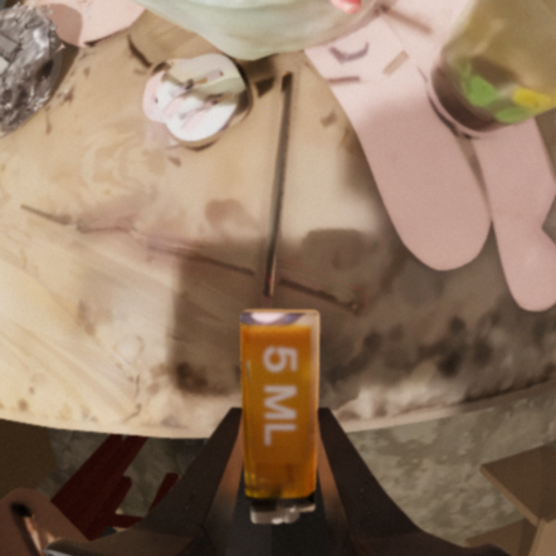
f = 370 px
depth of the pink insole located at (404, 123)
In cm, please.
17.2 cm
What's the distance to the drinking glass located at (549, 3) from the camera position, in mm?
71 mm
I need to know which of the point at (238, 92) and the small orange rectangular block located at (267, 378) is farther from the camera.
the point at (238, 92)
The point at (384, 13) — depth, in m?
0.170 m
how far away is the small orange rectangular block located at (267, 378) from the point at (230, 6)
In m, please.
0.118 m
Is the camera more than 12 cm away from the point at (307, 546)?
yes
